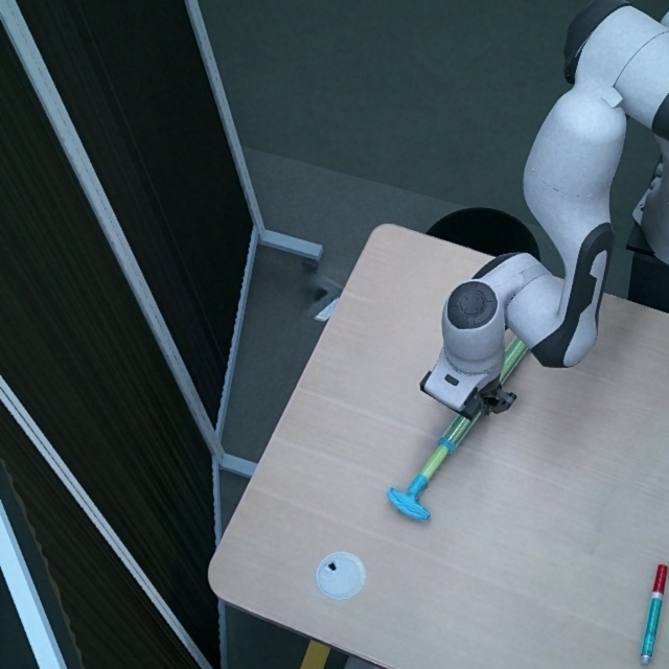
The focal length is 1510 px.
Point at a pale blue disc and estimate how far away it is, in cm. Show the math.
Location: (332, 575)
Edge pixels: (317, 575), (363, 575)
Apparent size = 363 − 317 = 46 px
Physical size ≈ 6.9 cm
Distance from the camera = focal length × physical size / apparent size = 1510 × 6.9 / 46 = 226.5 cm
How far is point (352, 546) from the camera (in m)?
2.297
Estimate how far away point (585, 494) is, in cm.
229.2
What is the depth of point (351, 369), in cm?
243.0
